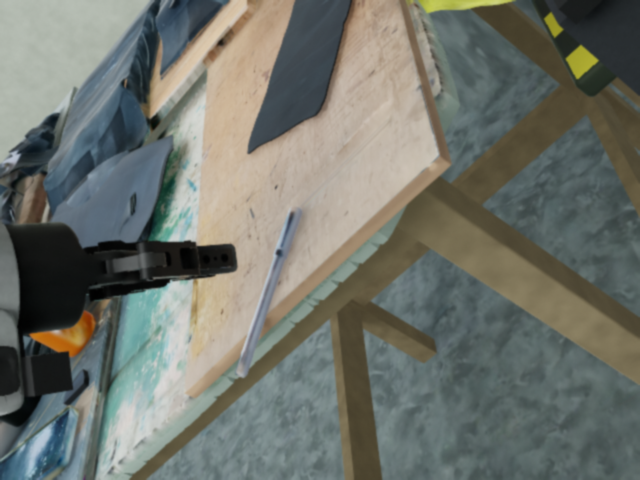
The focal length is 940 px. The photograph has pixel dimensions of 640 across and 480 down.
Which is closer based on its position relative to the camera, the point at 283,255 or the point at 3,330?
the point at 3,330

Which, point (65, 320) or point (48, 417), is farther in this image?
point (48, 417)

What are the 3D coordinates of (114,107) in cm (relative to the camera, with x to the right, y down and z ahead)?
(-28.4, -18.3, 129.8)

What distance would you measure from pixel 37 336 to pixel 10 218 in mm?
444

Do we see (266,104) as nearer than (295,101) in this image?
No

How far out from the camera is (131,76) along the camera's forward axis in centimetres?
132.4

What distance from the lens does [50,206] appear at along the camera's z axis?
137.1 cm

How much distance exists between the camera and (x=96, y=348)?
1.02 m

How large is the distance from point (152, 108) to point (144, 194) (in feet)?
0.65

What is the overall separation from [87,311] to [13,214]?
40.3 cm

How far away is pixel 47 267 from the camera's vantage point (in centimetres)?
61.1

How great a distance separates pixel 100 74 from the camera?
153.1 centimetres

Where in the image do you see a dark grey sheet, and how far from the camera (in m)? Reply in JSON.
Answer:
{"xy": [319, 25], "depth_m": 0.956}

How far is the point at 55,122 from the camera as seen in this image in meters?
1.67

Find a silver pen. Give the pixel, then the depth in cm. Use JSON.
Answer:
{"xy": [288, 227], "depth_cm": 77.1}

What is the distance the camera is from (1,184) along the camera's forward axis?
1.49 meters

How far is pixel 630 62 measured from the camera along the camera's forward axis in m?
0.64

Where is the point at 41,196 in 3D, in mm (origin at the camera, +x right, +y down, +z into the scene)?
(-436, -68, 1468)

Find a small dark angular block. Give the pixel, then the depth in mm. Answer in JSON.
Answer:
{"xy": [82, 383], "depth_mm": 977}

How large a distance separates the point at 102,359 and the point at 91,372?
0.69 inches
